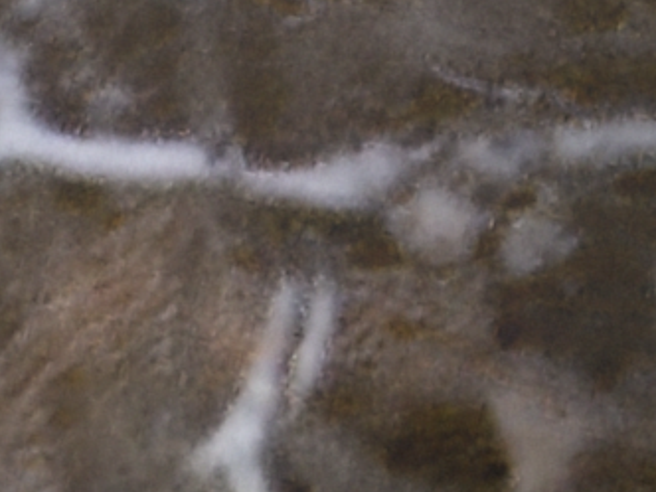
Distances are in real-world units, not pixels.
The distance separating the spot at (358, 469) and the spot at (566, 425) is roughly three centimetres.
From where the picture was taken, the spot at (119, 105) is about twenty-one centimetres away.
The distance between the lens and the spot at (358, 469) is twenty centimetres.
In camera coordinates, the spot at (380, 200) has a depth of twenty-one centimetres.
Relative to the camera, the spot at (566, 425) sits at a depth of twenty centimetres.
